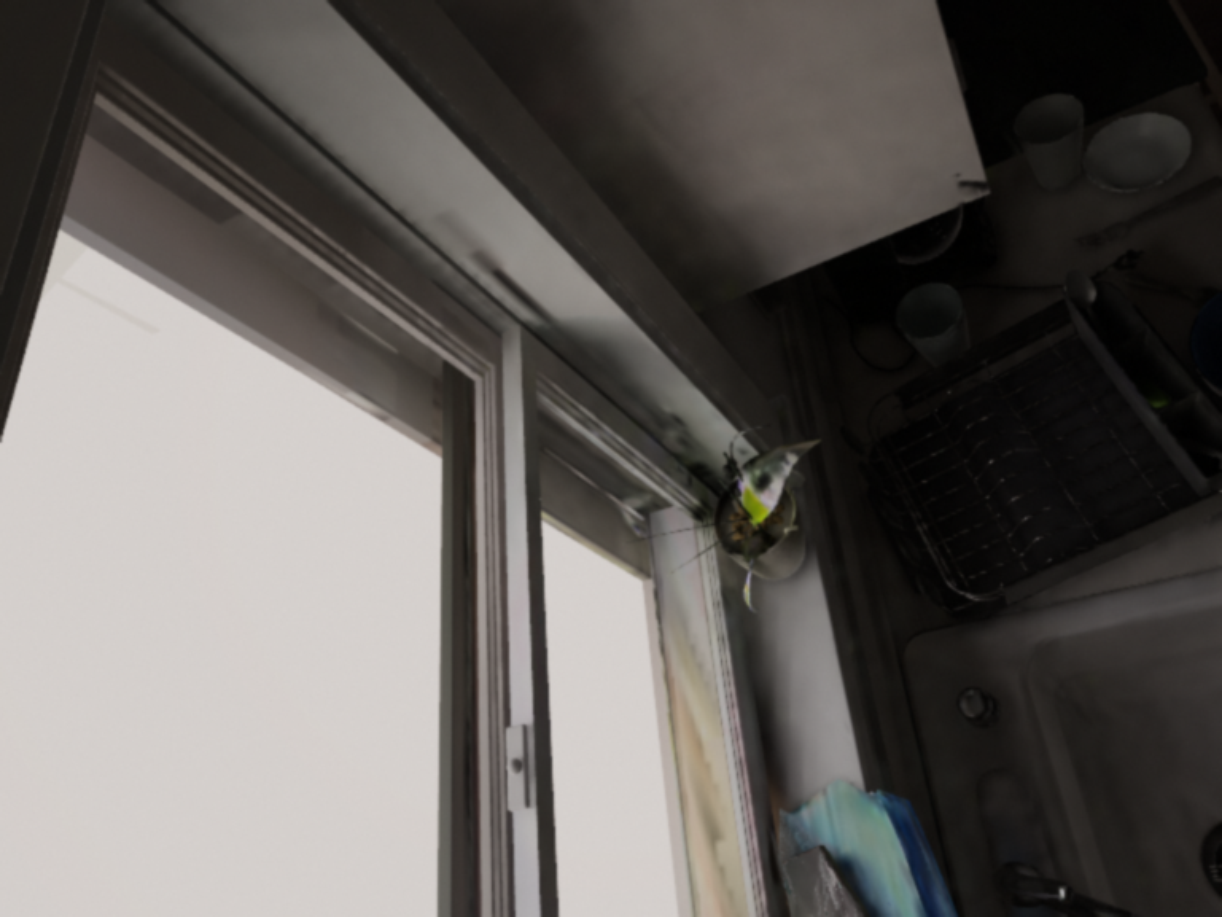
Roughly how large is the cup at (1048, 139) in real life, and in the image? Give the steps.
Actual span ~ 13.7 cm
Edge pixels: (1048, 95), (1048, 189)
Span in pixels = 189 - 95 = 94 px
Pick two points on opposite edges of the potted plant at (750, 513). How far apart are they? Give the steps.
Actual span ~ 10.2 cm
Edge pixels: (717, 502), (803, 531)
Span in pixels = sqrt((803 - 717)**2 + (531 - 502)**2) = 91 px
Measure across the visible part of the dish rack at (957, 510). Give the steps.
Actual span ~ 33.5 cm
Edge pixels: (966, 350), (1084, 571)
Span in pixels = sqrt((1084 - 966)**2 + (571 - 350)**2) = 251 px
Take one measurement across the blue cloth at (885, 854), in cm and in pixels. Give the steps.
Actual span ~ 9.1 cm
Edge pixels: (849, 883), (921, 827)
Span in pixels = sqrt((921 - 849)**2 + (883 - 827)**2) = 91 px
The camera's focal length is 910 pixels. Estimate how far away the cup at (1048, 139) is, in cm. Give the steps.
Depth = focal length * actual span / span in pixels = 910 * 13.7 / 94 = 132.6 cm
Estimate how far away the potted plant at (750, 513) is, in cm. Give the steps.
Depth = focal length * actual span / span in pixels = 910 * 10.2 / 91 = 102.0 cm
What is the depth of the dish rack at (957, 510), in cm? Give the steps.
Depth = focal length * actual span / span in pixels = 910 * 33.5 / 251 = 121.5 cm
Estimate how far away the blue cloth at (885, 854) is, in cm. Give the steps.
Depth = focal length * actual span / span in pixels = 910 * 9.1 / 91 = 91.0 cm
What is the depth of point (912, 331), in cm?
132.4
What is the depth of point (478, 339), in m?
0.782
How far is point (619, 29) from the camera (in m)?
0.719
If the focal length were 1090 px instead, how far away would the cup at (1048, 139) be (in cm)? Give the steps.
Depth = focal length * actual span / span in pixels = 1090 * 13.7 / 94 = 158.9 cm
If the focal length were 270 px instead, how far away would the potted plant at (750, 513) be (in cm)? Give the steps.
Depth = focal length * actual span / span in pixels = 270 * 10.2 / 91 = 30.3 cm
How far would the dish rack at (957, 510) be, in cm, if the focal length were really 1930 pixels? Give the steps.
Depth = focal length * actual span / span in pixels = 1930 * 33.5 / 251 = 257.6 cm
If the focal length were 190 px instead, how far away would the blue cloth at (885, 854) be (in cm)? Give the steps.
Depth = focal length * actual span / span in pixels = 190 * 9.1 / 91 = 19.0 cm
